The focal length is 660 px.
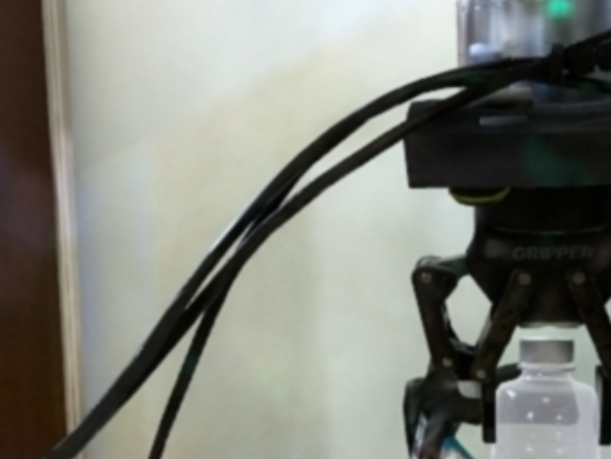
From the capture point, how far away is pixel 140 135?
1.169 metres

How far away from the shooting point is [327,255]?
0.821 m

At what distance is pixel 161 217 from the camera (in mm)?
1114

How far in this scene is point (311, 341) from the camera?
835 mm

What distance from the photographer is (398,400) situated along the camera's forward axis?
2.367 feet

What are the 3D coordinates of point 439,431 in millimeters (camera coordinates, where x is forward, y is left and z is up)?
(458, -98, -149)

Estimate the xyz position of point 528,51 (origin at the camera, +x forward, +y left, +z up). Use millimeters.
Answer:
(270, -92, 72)

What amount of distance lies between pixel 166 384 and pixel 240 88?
0.483 meters

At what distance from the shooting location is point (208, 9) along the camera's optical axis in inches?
40.59

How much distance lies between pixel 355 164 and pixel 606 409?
20.1 centimetres

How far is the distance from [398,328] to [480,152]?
1.713 ft

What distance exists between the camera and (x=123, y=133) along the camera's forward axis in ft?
3.979

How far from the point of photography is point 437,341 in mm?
332

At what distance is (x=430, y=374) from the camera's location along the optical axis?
46.7 centimetres

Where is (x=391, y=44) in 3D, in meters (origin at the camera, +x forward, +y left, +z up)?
(0.760, -0.100, 0.202)
